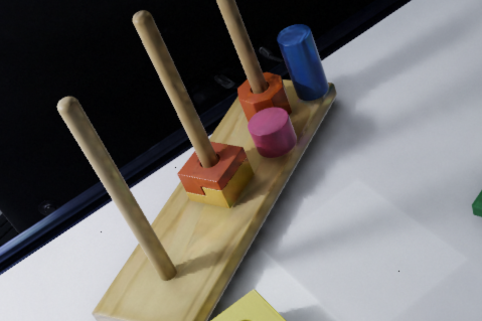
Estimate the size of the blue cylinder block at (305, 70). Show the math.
Actual size: about 6.6 cm
Endpoints: (290, 26), (315, 99)
Size in pixels = sqrt((315 - 290)^2 + (99 - 26)^2) = 77 px
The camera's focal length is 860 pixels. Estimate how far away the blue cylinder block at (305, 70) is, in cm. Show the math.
Distance = focal length * actual size / size in pixels = 860 * 6.6 / 77 = 73.7 cm
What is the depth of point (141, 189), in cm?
75.3
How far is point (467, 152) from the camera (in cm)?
68.5
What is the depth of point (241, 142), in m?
0.731
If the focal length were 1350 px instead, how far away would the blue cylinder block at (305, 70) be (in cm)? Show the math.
Distance = focal length * actual size / size in pixels = 1350 * 6.6 / 77 = 115.7 cm
